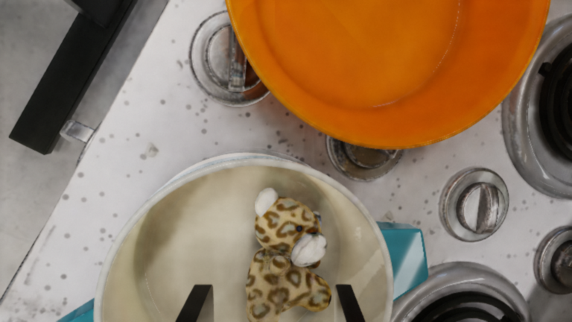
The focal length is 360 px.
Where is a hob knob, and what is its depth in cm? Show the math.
Position in the image: (482, 200)
Edges: (469, 230), (492, 184)
Apparent size = √((492 − 469)² + (230 − 184)²) = 51 px
Actual size ≈ 3.5 cm
Depth = focal length × actual size / apparent size = 360 × 3.5 / 51 = 24.7 cm
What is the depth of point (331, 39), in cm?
20.2
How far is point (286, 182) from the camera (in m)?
0.204
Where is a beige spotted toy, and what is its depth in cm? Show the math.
Position in the image: (294, 238)
Edges: (288, 197), (288, 309)
Apparent size = 309 − 197 = 112 px
Actual size ≈ 5.7 cm
Depth = focal length × actual size / apparent size = 360 × 5.7 / 112 = 18.3 cm
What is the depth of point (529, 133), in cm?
24.6
